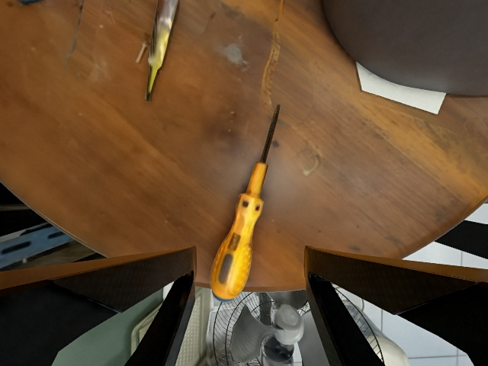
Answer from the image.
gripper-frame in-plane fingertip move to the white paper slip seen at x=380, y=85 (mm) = right 112, then up 112
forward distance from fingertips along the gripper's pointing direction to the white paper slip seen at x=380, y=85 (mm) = 72
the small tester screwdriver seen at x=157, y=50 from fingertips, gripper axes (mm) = left 69, then up 133, then forward 62
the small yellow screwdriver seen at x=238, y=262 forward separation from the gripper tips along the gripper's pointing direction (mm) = 44
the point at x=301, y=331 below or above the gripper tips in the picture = below
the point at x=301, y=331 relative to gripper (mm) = right 126, then down 316, then forward 268
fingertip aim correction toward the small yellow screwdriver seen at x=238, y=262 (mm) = left 7, then down 27
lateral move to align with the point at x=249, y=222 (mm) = right 2
